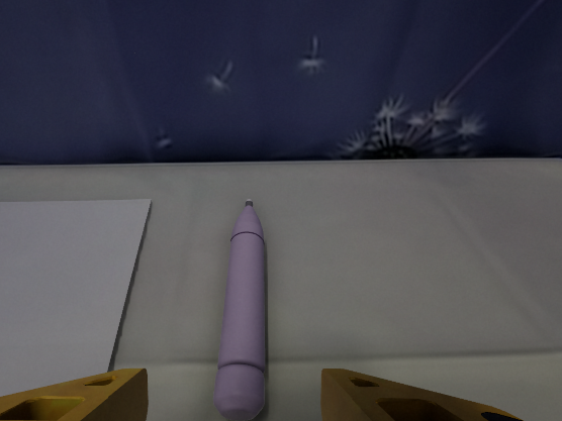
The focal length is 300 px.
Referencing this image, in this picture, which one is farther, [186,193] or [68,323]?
[186,193]

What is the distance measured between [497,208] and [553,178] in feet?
0.309

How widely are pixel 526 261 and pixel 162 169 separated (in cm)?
28.9

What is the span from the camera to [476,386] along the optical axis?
162 millimetres

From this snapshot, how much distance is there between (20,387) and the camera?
0.429 feet

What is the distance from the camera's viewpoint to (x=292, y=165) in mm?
296

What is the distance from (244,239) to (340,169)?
5.84 inches

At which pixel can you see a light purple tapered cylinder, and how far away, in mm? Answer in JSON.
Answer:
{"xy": [246, 326], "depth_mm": 145}

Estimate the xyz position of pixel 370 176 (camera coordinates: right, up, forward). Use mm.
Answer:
(81, 34, 292)

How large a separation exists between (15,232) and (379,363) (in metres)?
0.245

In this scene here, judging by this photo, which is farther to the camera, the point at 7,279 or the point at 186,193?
the point at 186,193

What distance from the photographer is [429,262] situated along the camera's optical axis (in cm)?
21.8

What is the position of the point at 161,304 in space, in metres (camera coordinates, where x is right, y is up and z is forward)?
(-0.070, -0.053, 0.172)

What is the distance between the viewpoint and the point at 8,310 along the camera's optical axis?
15.5 centimetres

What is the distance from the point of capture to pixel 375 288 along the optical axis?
0.198 m

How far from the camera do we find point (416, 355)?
0.169 metres

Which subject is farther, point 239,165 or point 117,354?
point 239,165

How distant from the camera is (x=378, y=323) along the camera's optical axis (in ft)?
0.591
